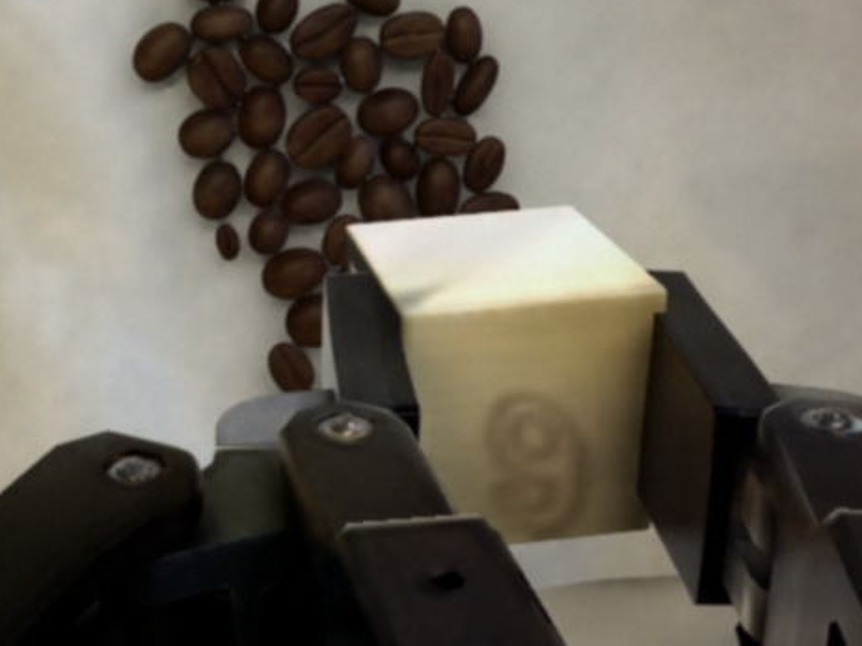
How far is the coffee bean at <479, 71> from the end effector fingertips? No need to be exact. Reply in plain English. That's about 8cm.
